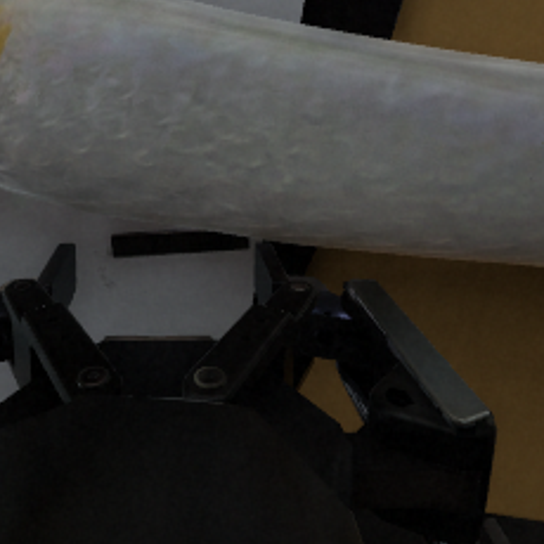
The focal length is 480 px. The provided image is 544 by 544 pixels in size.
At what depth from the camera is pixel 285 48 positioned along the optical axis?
0.123m

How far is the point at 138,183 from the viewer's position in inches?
5.10

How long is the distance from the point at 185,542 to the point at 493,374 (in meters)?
0.261

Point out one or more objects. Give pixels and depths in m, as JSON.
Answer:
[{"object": "flat dark bar", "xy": [176, 247], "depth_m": 0.202}]

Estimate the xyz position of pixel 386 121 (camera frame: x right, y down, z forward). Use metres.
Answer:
(0.031, -0.043, 0.135)

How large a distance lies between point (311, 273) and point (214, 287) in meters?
0.054

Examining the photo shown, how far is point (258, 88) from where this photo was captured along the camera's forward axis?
0.407ft

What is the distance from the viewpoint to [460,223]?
154mm

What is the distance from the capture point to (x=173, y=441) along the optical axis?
0.233 feet

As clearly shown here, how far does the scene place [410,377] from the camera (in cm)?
12.6

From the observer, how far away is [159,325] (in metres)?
0.221

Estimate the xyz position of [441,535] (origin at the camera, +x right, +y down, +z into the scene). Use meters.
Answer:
(0.031, 0.049, 0.124)

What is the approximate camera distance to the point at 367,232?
15.3 cm
